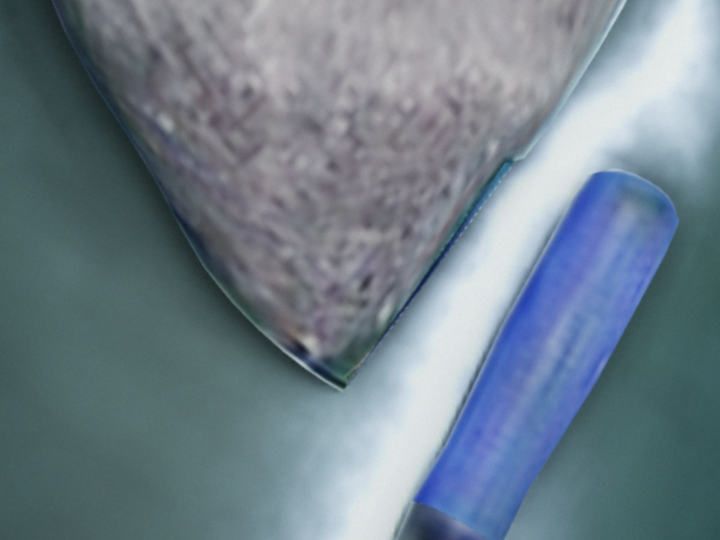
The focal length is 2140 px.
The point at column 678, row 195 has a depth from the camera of 39.8 cm.
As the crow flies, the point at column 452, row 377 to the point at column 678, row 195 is 5.5 cm.
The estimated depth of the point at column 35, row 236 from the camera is 38.2 cm.
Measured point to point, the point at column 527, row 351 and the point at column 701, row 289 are 4.3 cm apart.
